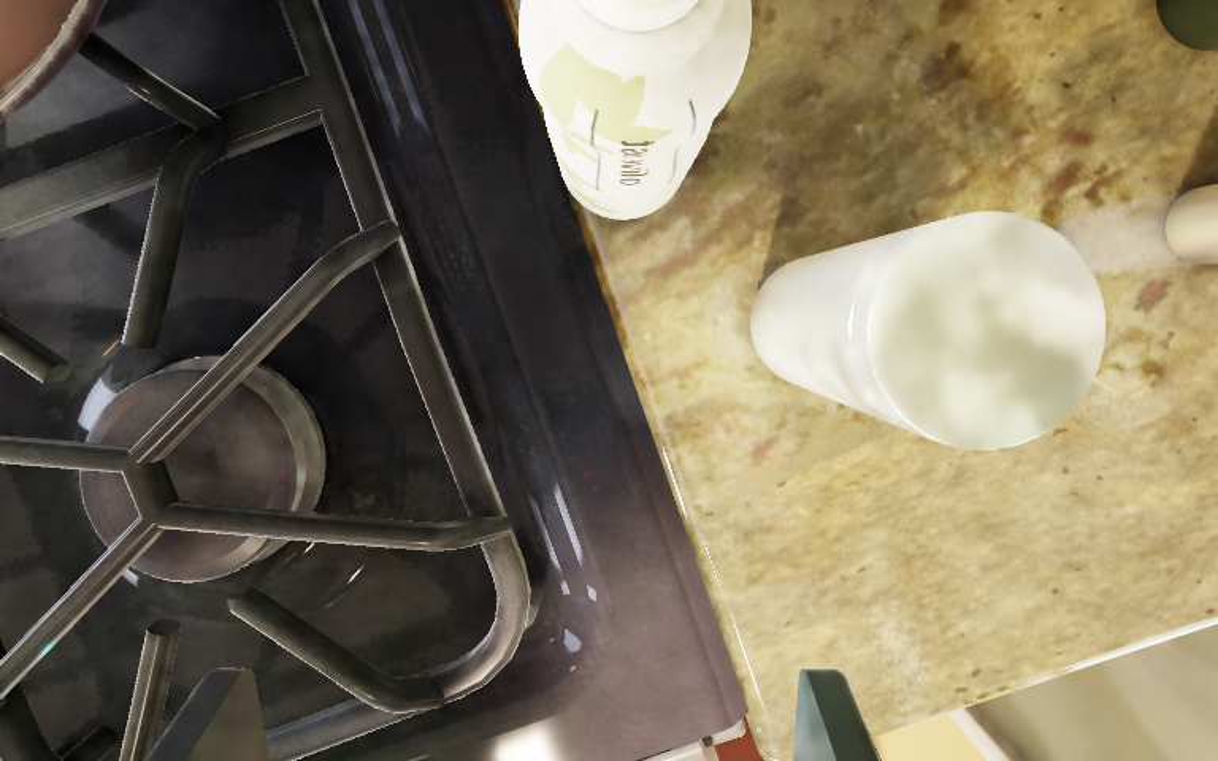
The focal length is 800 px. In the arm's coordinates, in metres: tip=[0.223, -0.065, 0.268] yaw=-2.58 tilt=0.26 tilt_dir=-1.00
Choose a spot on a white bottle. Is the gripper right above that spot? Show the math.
White bottle: at (660, 111)
Going straight down, the gripper lands at: (579, 460)
Gap right in the picture ≈ 0.024 m
Gap up in the picture ≈ 0.103 m
Picture right, in the arm's axes = (cos(yaw), sin(yaw)) = (cos(-2.58), sin(-2.58)) = (-0.846, -0.533)
Picture up, in the arm's axes = (-sin(yaw), cos(yaw)) = (0.533, -0.846)
Move = gap right × picture right + gap up × picture up = 0.024 × (-0.846, -0.533) + 0.103 × (0.533, -0.846) = (0.035, -0.100) m
New position = tip + move = (0.223, -0.065) + (0.035, -0.100) = (0.258, -0.165) m
Length of the move = √(0.035² + (-0.100)²) = 0.106 m
Lined up (within 0.02 m)? 0.106 ≥ 0.02, so no
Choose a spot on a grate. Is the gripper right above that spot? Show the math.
Grate: at (186, 152)
Going straight down, the gripper lands at: (579, 460)
Gap right in the picture ≈ -0.132 m
Gap up in the picture ≈ 0.115 m
Picture right, in the arm's axes = (cos(yaw), sin(yaw)) = (cos(-2.58), sin(-2.58)) = (-0.846, -0.533)
Picture up, in the arm's axes = (-sin(yaw), cos(yaw)) = (0.533, -0.846)
Move = gap right × picture right + gap up × picture up = -0.132 × (-0.846, -0.533) + 0.115 × (0.533, -0.846) = (0.173, -0.027) m
New position = tip + move = (0.223, -0.065) + (0.173, -0.027) = (0.396, -0.092) m
Length of the move = √(0.173² + (-0.027)²) = 0.175 m
Lined up (within 0.02 m)? 0.175 ≥ 0.02, so no
